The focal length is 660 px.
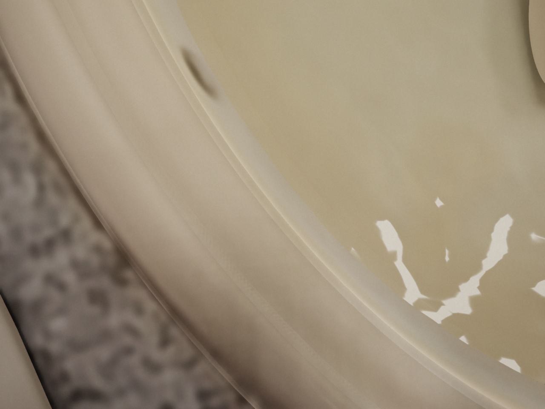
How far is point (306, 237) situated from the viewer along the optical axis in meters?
0.215

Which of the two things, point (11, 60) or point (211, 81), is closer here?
point (11, 60)

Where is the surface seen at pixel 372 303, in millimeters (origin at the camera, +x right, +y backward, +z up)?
(33, -213, -32)

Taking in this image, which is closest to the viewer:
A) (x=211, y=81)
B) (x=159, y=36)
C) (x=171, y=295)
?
(x=171, y=295)

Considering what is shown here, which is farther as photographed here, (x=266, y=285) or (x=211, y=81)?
(x=211, y=81)

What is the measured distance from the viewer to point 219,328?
17.6 centimetres

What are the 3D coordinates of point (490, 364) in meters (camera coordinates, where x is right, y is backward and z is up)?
(0.075, -0.225, -0.055)

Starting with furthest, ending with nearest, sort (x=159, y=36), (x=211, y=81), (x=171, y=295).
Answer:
1. (x=211, y=81)
2. (x=159, y=36)
3. (x=171, y=295)

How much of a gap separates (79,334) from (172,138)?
6.2cm

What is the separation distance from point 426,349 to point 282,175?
0.077m

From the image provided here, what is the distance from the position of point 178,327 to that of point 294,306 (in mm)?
33

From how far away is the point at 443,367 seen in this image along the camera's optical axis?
200mm

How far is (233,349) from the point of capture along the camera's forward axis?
6.89 inches

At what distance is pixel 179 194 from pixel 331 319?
0.183ft

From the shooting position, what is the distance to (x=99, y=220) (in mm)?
190

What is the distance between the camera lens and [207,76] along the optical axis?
233 millimetres

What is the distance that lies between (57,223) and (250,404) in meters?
0.076

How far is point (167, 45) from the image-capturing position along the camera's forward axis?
21.3 centimetres

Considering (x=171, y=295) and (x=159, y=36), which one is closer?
(x=171, y=295)

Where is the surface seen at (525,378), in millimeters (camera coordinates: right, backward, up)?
(87, -225, -60)

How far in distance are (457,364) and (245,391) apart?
0.254 ft

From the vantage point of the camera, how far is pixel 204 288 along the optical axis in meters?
0.177

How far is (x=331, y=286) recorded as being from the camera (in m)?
0.190
